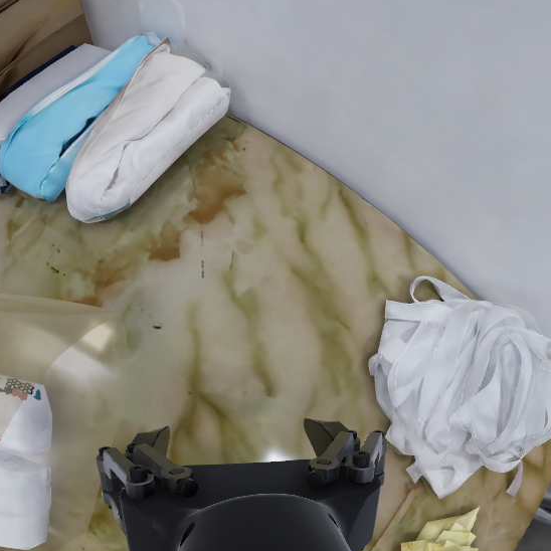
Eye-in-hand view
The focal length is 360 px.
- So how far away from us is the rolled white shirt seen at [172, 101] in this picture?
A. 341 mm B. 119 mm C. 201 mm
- A.
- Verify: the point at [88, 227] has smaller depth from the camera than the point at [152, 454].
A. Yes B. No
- B.
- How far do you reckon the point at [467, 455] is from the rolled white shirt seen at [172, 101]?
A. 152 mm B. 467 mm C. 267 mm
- B.
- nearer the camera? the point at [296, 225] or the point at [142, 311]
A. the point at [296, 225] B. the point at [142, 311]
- B.
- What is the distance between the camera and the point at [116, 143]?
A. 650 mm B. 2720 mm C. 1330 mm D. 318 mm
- D.
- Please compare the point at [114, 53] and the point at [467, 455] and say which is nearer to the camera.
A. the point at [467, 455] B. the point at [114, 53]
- A.
